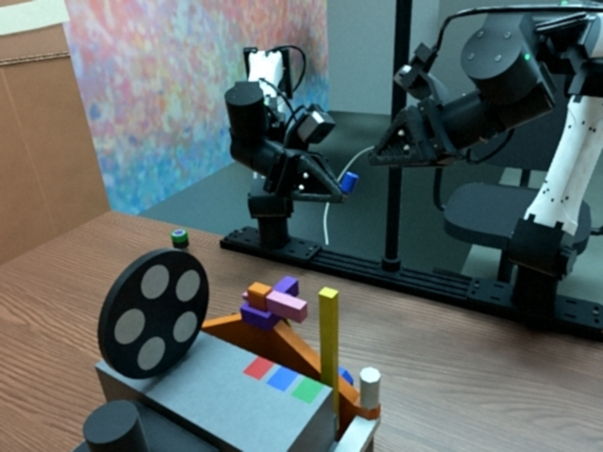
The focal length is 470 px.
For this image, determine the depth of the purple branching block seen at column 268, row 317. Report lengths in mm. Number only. 415
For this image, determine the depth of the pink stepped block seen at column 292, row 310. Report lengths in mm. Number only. 402
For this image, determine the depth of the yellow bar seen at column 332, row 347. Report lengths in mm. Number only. 373
